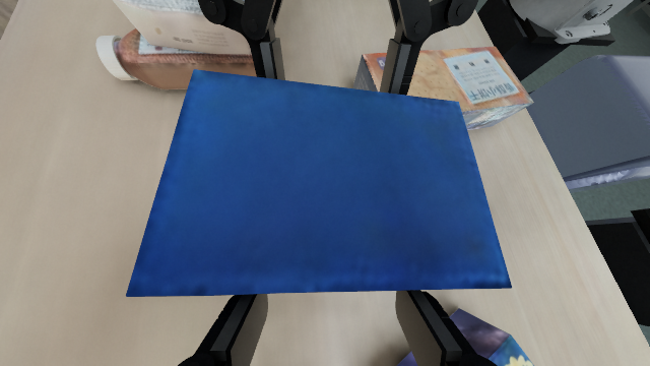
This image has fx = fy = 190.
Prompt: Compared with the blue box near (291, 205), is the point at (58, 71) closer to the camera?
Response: No

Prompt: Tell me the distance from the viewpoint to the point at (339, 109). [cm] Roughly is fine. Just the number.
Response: 11

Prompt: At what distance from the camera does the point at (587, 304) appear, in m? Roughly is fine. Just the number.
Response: 0.23

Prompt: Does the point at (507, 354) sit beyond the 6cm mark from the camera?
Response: Yes

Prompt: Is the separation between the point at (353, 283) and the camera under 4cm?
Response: No

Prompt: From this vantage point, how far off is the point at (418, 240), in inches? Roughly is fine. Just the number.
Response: 3

